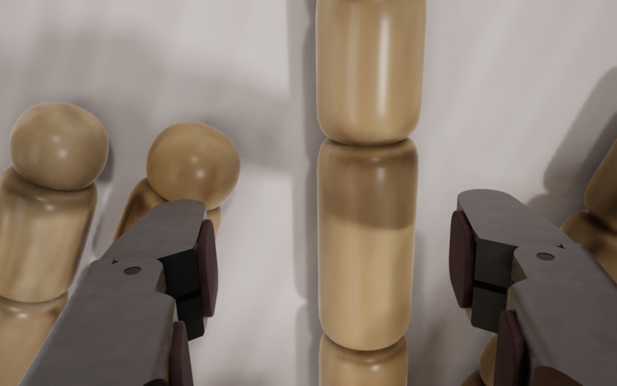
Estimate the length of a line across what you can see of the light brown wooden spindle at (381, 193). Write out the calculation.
Real span ≈ 4.6 cm
Edge pixels: (317, 193), (417, 193)
Apparent span = 417 - 317 = 100 px
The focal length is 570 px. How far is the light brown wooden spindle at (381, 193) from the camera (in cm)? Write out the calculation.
Distance from the camera = focal length * real span / apparent span = 570 * 4.6 / 100 = 26.2 cm
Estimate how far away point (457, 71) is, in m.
0.28
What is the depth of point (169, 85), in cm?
29.1
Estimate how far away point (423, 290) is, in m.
0.32
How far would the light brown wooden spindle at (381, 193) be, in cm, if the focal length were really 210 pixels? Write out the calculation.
Distance from the camera = focal length * real span / apparent span = 210 * 4.6 / 100 = 9.7 cm
